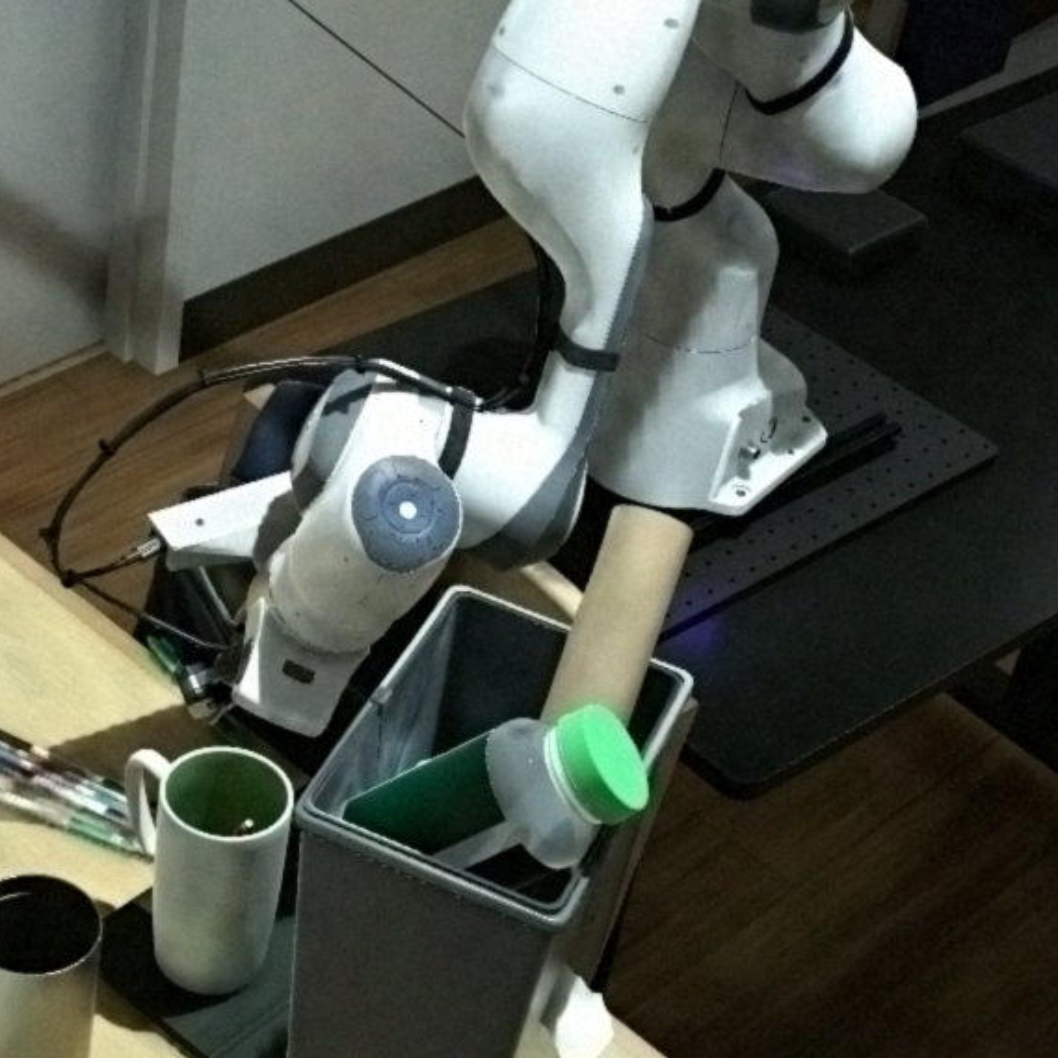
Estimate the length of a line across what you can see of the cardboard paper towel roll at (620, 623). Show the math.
Real size ~ 4.6 cm
Edge pixels: (578, 609), (657, 636)
Apparent size = sqrt((657 - 578)**2 + (636 - 609)**2) = 83 px
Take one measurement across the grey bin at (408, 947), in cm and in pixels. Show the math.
Real size ~ 14.4 cm
Edge pixels: (297, 898), (555, 980)
Apparent size = sqrt((555 - 297)**2 + (980 - 898)**2) = 271 px
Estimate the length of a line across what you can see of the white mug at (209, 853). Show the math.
Real size ~ 16.5 cm
Edge pixels: (209, 747), (209, 994)
Apparent size = 994 - 747 = 247 px
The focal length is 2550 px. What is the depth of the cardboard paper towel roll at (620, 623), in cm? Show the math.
Depth = focal length * real size / apparent size = 2550 * 4.6 / 83 = 141.3 cm
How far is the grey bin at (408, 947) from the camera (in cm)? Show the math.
Depth = focal length * real size / apparent size = 2550 * 14.4 / 271 = 135.5 cm
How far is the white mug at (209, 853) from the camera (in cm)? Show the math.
Depth = focal length * real size / apparent size = 2550 * 16.5 / 247 = 170.3 cm
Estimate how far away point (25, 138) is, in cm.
325.1
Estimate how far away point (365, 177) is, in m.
3.659
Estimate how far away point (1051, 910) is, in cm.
290.3
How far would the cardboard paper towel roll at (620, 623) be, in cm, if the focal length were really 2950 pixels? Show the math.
Depth = focal length * real size / apparent size = 2950 * 4.6 / 83 = 163.5 cm
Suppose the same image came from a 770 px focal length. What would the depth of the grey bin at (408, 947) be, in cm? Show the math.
Depth = focal length * real size / apparent size = 770 * 14.4 / 271 = 40.9 cm
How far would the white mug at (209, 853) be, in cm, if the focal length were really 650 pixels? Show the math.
Depth = focal length * real size / apparent size = 650 * 16.5 / 247 = 43.4 cm
